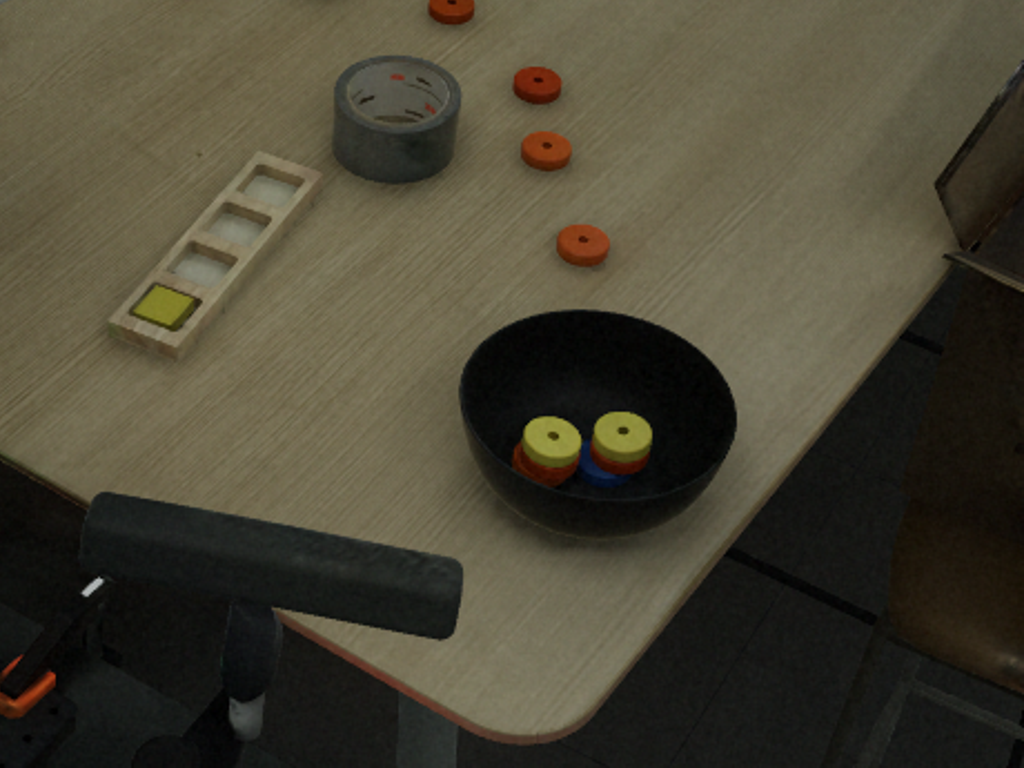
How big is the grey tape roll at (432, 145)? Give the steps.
Physical span ≈ 9.1 cm
Edges: (332, 120), (458, 120)
Span in pixels = 458 - 332 = 126 px
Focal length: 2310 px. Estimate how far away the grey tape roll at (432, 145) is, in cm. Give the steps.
Distance = focal length * physical span / span in pixels = 2310 * 9.1 / 126 = 166.8 cm
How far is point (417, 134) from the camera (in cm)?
165.5
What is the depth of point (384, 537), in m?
1.421
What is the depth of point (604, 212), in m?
1.670
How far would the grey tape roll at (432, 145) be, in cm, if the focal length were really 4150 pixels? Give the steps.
Distance = focal length * physical span / span in pixels = 4150 * 9.1 / 126 = 299.7 cm
